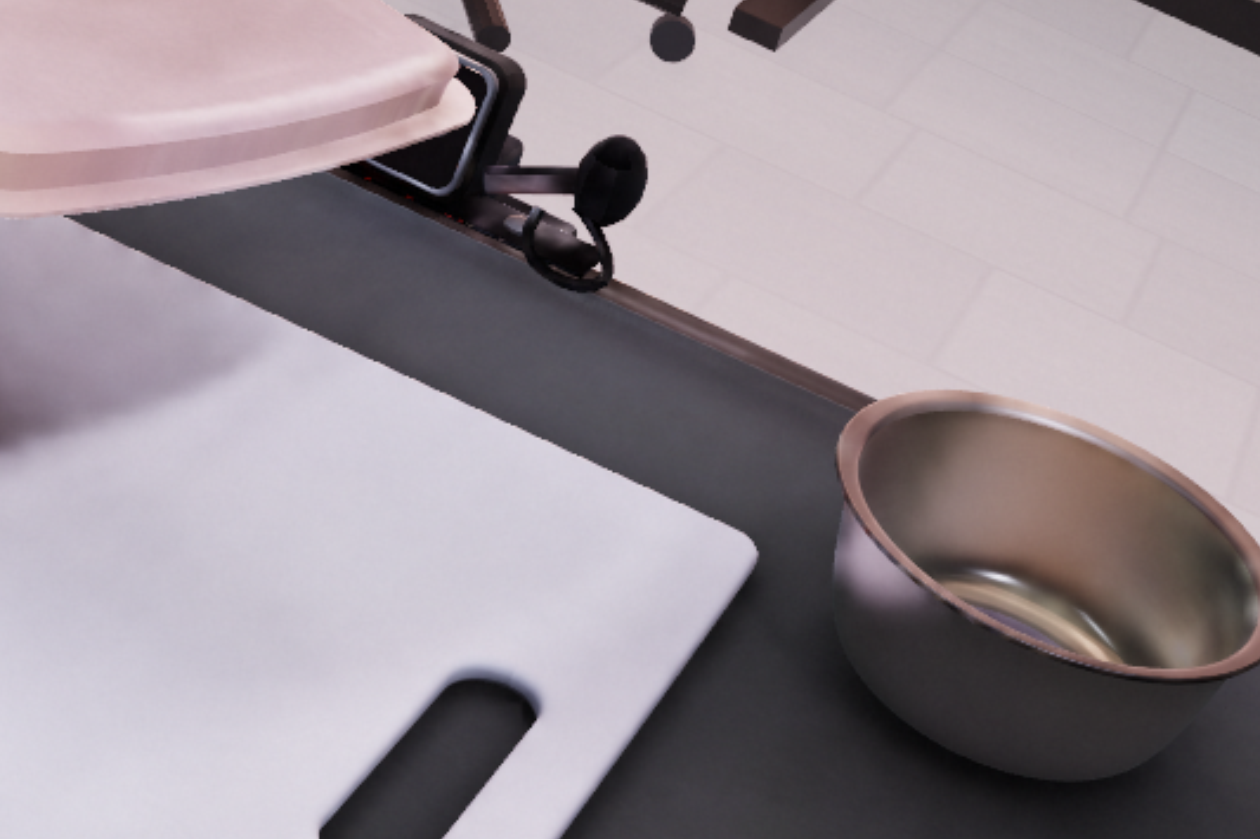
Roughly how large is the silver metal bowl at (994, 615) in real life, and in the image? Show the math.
Physical span ≈ 10.0 cm
Edges: (844, 497), (1219, 685)
Apparent span = √((1219 − 844)² + (685 − 497)²) = 419 px
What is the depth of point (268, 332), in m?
0.630
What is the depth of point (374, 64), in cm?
51.5
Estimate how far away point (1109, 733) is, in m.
0.575
